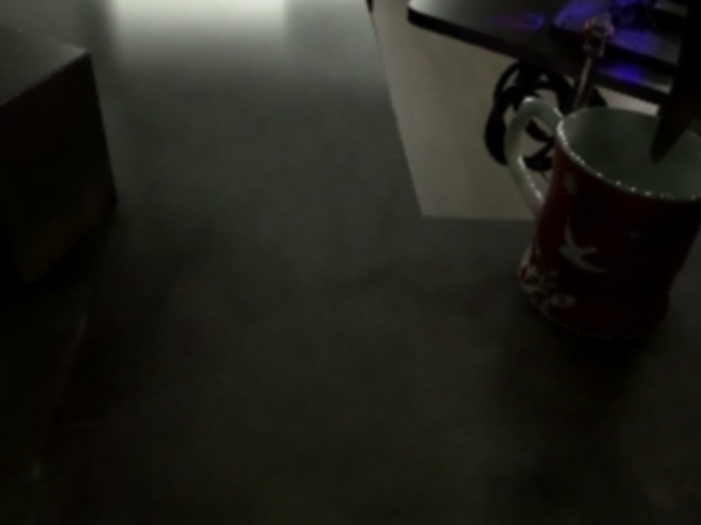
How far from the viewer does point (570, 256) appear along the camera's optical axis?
1.198 ft

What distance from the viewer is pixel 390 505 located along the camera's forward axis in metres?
0.289

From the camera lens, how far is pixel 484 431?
0.322 meters

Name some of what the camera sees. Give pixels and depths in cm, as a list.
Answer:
- red mug (616,283): 35.7 cm

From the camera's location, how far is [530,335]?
376mm

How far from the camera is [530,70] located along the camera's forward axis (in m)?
0.840

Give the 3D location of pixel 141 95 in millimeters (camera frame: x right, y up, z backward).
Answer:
(-127, 107, -551)

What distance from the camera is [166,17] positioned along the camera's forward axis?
2.163 ft

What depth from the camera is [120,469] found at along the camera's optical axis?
0.302 meters

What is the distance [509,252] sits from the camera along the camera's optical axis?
0.437m
